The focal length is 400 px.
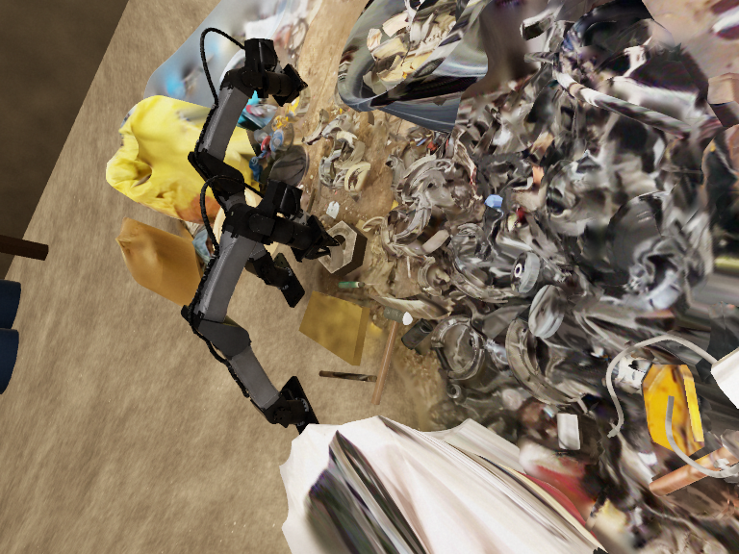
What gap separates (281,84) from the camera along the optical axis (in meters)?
1.085

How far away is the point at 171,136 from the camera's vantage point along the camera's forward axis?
1.312 m

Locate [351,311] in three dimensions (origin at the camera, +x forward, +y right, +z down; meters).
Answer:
(1.032, -0.046, 0.088)

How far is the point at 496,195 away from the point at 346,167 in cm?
57.5

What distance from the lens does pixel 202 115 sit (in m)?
1.411

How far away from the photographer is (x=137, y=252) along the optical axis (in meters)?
1.305

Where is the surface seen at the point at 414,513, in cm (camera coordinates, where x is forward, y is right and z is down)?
(47.9, 5.3, 28.2)

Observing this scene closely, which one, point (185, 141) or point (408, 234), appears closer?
point (408, 234)

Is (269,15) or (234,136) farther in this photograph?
(269,15)

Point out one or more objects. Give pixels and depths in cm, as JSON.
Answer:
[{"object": "yellow rectangular block", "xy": [321, 318], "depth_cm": 109.6}]

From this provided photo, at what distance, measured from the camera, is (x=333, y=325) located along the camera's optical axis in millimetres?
1063

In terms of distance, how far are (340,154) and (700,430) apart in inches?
41.53

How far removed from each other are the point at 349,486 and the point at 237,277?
1.500 feet

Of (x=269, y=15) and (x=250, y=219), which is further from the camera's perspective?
(x=269, y=15)

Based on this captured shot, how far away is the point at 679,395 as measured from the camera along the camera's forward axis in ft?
1.633

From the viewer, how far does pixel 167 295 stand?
1.432 m

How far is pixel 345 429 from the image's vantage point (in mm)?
561

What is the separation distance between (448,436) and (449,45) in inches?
24.73
